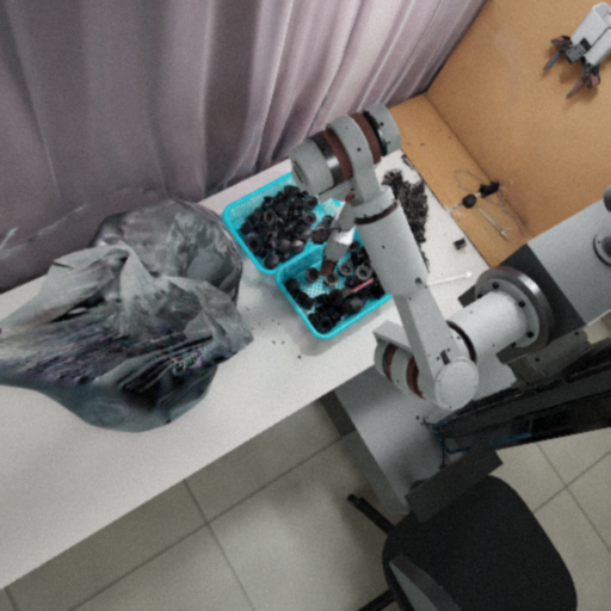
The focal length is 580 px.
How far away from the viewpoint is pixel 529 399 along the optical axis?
4.156 ft

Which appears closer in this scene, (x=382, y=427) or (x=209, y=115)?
(x=209, y=115)

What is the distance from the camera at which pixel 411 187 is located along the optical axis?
1624mm

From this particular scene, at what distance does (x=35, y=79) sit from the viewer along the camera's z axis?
2.851 feet

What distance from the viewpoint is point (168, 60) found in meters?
1.00

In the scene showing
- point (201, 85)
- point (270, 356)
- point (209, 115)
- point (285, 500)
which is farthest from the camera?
point (285, 500)

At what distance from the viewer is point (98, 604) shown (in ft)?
5.90

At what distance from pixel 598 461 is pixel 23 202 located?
2.19 meters

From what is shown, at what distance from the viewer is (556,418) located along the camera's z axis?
1.26m

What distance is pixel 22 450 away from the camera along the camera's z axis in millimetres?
1227

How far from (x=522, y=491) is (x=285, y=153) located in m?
1.52

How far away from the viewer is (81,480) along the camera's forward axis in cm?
122.9

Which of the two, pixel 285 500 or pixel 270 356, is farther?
pixel 285 500

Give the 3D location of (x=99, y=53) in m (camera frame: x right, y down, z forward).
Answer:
(-0.321, -0.394, 0.907)

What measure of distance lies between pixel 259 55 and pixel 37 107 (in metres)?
0.39

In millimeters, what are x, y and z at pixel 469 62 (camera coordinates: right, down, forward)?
(444, -657, 1571)

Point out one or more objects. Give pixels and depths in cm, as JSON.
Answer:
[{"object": "turquoise basket", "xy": [228, 213], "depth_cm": 144.0}]

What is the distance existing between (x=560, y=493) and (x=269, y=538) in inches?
43.64
